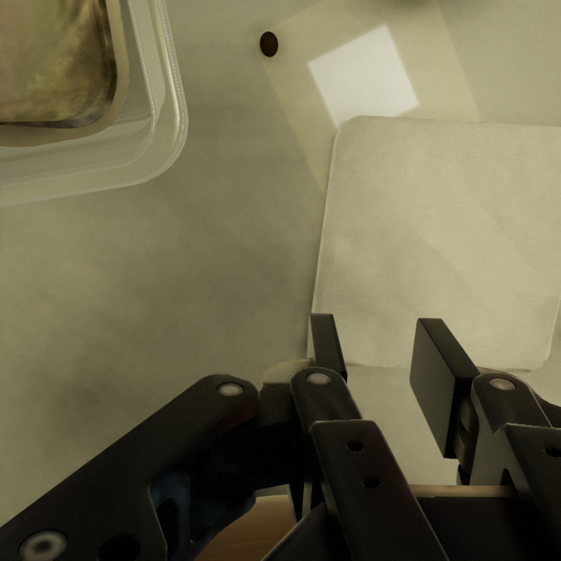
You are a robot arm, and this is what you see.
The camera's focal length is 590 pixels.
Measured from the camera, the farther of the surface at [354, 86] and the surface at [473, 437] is the surface at [354, 86].
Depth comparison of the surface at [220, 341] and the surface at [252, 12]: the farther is the surface at [220, 341].
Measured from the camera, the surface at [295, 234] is 29.1 cm away.
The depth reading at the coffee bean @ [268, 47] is 26.1 cm.
